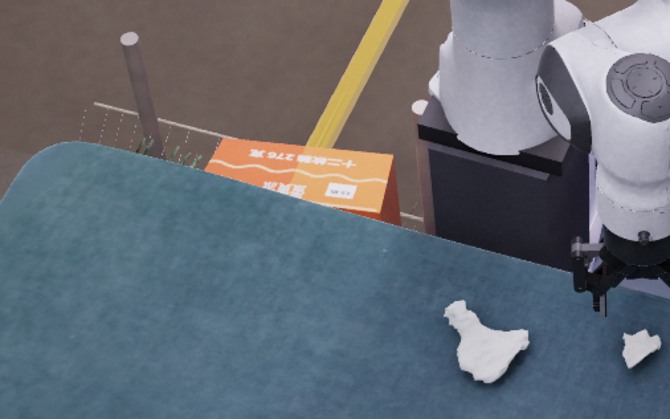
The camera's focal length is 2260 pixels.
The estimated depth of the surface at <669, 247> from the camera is 2.14 m.
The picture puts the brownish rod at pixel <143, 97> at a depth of 2.92 m.
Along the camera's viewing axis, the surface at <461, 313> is 2.33 m out.
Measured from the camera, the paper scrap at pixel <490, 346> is 2.32 m away.
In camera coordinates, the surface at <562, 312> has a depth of 2.37 m.
